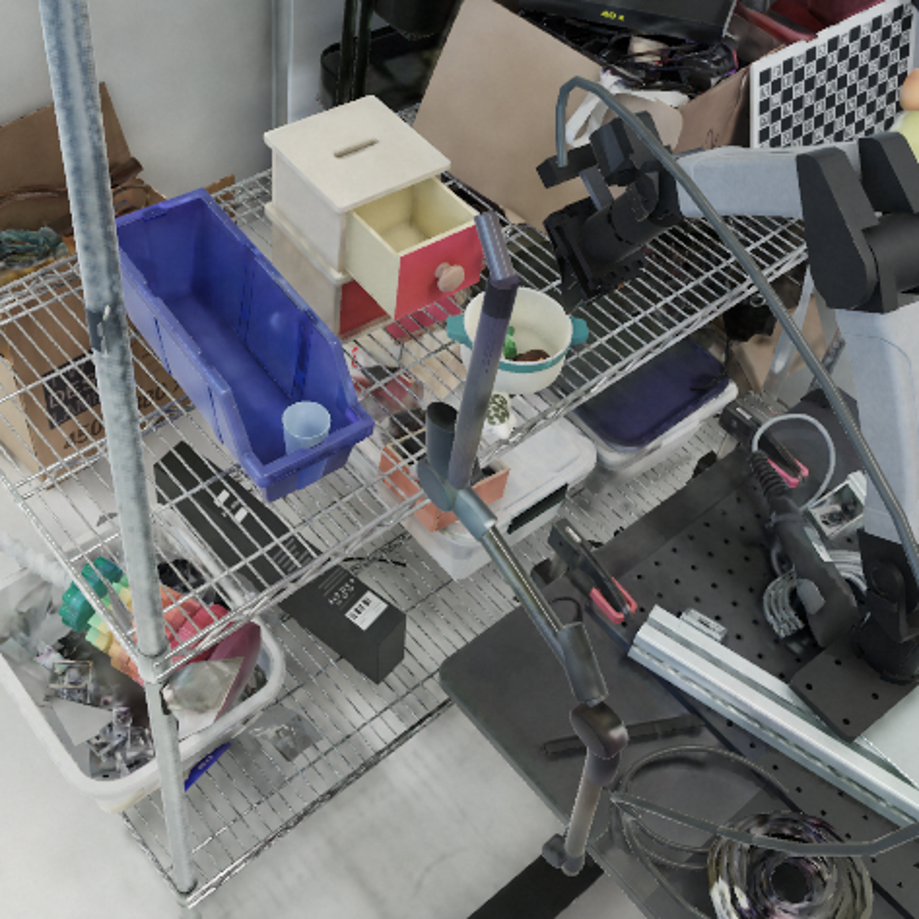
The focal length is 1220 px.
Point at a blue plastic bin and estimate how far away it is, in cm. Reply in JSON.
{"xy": [216, 327], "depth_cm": 143.0}
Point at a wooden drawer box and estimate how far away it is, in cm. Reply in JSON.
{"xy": [389, 222], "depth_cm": 138.2}
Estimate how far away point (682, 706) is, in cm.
110.1
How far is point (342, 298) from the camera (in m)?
1.384
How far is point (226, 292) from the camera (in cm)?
142.0
